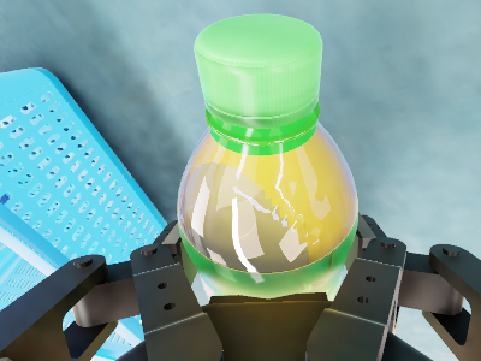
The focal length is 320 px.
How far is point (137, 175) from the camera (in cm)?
26.3
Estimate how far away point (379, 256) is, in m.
0.098
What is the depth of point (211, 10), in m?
0.156
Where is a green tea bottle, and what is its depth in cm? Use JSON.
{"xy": [267, 218], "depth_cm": 8.5}
